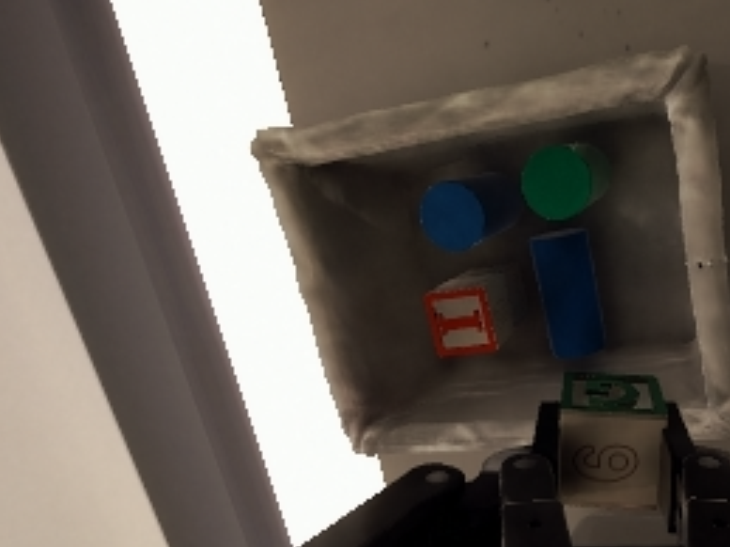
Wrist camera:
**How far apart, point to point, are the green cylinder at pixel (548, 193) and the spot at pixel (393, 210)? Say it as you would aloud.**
eleven centimetres

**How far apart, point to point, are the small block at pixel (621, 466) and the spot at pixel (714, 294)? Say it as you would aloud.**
nine centimetres

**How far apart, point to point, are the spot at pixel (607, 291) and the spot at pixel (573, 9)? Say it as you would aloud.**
thirteen centimetres

